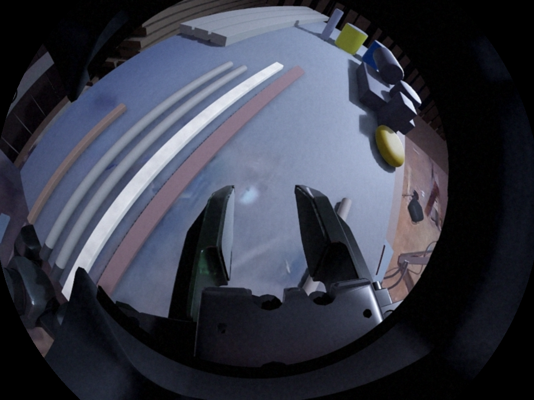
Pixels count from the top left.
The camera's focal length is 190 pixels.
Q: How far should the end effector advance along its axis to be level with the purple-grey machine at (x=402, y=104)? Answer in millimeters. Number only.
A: 262
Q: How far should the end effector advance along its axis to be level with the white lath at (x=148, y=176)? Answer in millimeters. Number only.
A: 88
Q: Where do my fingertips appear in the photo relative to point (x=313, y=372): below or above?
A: above
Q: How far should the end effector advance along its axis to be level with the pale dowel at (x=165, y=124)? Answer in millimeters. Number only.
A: 154
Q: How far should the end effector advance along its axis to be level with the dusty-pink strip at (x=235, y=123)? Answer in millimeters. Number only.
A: 184
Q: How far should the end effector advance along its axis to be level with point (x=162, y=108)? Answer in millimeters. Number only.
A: 182
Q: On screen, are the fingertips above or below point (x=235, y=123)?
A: below
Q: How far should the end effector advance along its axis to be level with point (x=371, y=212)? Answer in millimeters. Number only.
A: 112
